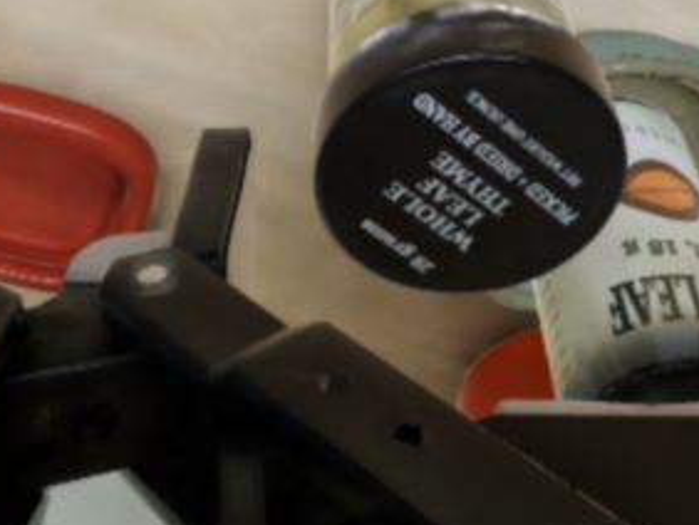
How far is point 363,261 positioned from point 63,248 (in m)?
0.162

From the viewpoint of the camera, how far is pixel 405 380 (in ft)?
0.313

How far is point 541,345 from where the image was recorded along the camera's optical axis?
342mm

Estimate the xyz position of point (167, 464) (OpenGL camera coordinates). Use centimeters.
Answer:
(-2.1, -2.3, -12.4)

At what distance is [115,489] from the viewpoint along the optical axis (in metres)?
0.350

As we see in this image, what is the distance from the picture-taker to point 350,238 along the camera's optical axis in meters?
0.179

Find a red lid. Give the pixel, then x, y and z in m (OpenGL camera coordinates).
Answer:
[87,182], at (-0.073, 0.023, -0.304)

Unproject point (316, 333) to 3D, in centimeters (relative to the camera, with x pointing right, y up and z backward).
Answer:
(-0.3, -0.6, -10.1)

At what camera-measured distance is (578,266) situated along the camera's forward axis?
0.781ft

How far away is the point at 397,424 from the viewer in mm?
90

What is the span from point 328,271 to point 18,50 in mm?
113

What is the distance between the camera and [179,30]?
0.274 meters

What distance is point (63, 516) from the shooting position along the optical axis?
13.23 inches
